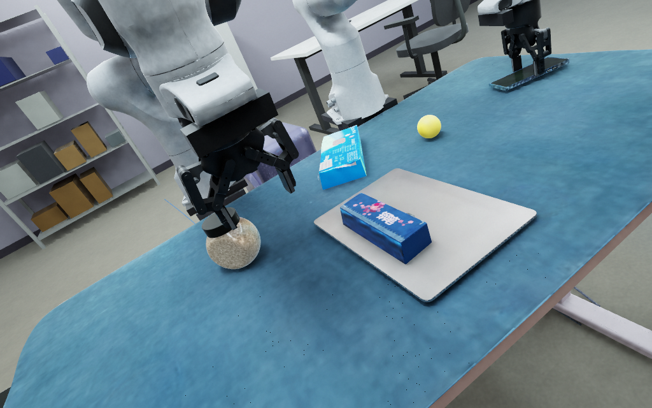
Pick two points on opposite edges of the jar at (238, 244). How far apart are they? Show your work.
True size ≈ 9.5 cm
Edges: (212, 260), (258, 232)
Size in pixels = √((258 − 212)² + (260 − 232)²) = 54 px
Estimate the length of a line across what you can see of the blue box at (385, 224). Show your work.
True size ≈ 6.4 cm
Edges: (373, 244), (396, 208)
Size in pixels = √((396 − 373)² + (244 − 208)²) = 43 px
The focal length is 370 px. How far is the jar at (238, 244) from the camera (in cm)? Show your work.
Depth = focal length × true size / size in pixels = 370 × 9.5 / 54 = 65.1 cm
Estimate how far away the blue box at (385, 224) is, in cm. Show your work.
Depth = focal length × true size / size in pixels = 370 × 6.4 / 43 = 55.1 cm
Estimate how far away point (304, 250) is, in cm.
64.8
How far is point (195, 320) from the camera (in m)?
0.597
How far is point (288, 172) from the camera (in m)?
0.494
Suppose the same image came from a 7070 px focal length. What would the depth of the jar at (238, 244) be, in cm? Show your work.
Depth = focal length × true size / size in pixels = 7070 × 9.5 / 54 = 1243.8 cm
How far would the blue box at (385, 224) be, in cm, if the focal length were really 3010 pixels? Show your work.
Depth = focal length × true size / size in pixels = 3010 × 6.4 / 43 = 448.0 cm
